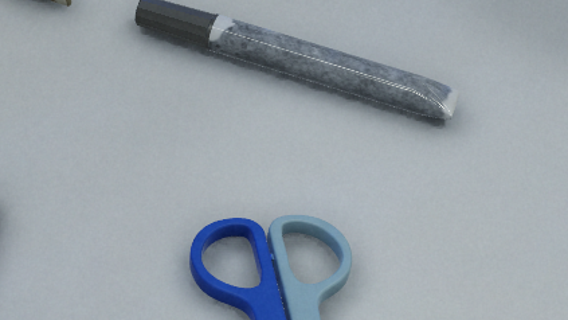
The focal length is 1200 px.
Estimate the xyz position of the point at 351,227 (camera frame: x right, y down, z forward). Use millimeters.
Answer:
(23, 23, 413)

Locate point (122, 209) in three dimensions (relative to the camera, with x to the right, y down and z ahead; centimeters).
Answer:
(-5.5, 1.7, 40.7)

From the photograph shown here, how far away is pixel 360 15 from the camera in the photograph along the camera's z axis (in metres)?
0.506

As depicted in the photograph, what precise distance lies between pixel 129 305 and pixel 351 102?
0.435 ft

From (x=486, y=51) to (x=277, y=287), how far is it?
170 millimetres

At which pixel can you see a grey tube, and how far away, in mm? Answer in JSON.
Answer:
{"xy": [373, 75], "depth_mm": 455}

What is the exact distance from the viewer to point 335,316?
1.257 feet

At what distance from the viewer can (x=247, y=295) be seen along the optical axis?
0.375 metres

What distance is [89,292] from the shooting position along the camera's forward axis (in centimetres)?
37.8

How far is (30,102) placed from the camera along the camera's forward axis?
1.444 ft

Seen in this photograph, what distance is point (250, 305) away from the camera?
37.3 cm

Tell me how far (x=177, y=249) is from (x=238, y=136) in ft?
0.201

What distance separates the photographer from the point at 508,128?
0.463 meters

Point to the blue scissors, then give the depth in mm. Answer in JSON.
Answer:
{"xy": [269, 313], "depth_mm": 370}

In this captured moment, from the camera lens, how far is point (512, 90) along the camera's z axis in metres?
0.481
